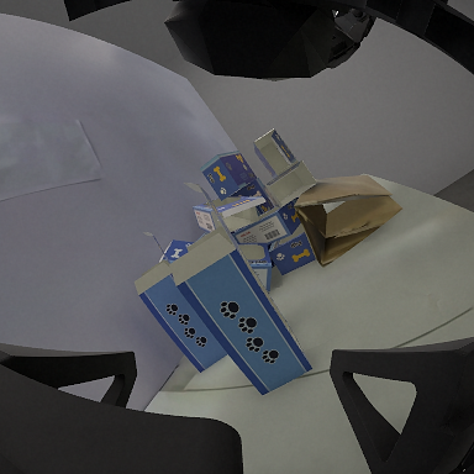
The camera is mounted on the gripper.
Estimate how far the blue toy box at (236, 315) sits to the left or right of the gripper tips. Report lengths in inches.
0.2 inches to the right
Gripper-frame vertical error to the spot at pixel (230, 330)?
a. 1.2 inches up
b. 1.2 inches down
b
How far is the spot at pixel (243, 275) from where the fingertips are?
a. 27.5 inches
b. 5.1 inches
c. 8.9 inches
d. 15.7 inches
b
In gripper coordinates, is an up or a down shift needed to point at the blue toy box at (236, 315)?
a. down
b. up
a
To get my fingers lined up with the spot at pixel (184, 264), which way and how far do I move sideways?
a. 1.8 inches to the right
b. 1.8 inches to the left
b
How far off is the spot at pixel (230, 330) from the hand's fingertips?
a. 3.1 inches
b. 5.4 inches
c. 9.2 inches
b
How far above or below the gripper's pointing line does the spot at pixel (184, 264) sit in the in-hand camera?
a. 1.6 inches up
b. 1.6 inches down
a
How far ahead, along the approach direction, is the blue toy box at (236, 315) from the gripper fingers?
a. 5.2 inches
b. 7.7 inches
a
